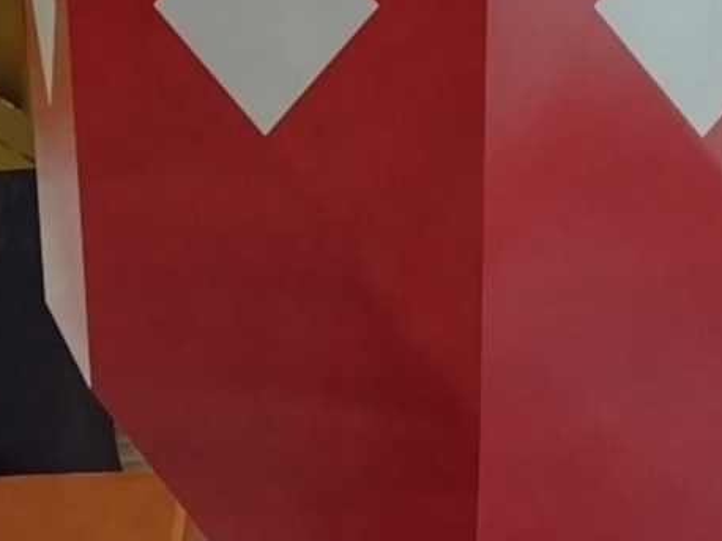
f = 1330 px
Query: Distance of point (268, 333) from the lens in mm? Write numbers in words.
Result: Sixty-six millimetres.
Query: Need to know the nearer one: point (22, 275) or point (541, 328).
Result: Point (541, 328).
Query: Point (596, 385) is how far from the camera in mm? Write numbers in words.
Result: Sixty-three millimetres.
Query: Would you say point (0, 428) is behind point (316, 415), depth-wise, from the camera's view?
Result: Yes.
Query: Say the depth of point (522, 267). Report lengths in mm. Write numbers in words.
Result: Sixty-one millimetres.
Query: What's the spatial distance between point (316, 415) and point (0, 428) in mm? Write numbers in words.
Result: One hundred twenty-two millimetres.
